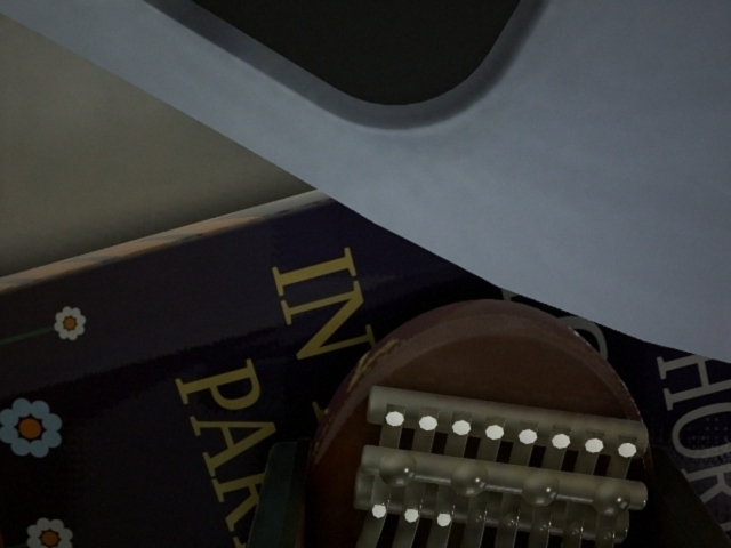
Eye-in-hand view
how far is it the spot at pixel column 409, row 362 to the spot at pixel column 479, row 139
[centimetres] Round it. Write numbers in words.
Four centimetres.
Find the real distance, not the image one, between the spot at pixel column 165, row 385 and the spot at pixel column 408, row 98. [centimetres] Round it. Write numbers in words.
Seven centimetres.
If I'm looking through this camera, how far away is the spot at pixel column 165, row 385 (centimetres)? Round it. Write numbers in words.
Fourteen centimetres.
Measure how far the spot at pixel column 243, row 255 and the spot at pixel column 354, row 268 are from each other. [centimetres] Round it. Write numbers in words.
Two centimetres.
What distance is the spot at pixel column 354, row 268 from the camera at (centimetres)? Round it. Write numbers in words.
Fourteen centimetres.
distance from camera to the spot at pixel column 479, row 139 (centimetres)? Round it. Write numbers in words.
Ten centimetres.
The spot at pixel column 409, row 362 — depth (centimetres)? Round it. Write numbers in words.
Eleven centimetres.
